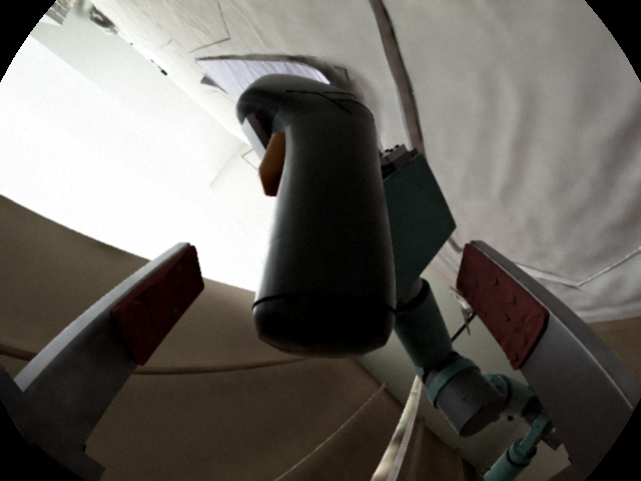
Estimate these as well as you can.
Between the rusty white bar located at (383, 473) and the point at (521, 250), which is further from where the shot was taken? point at (521, 250)
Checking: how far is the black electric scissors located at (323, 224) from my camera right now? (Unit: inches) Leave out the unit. 2.9
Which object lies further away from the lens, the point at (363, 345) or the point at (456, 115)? point at (456, 115)
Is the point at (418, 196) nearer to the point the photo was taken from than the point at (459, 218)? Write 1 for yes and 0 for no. 1
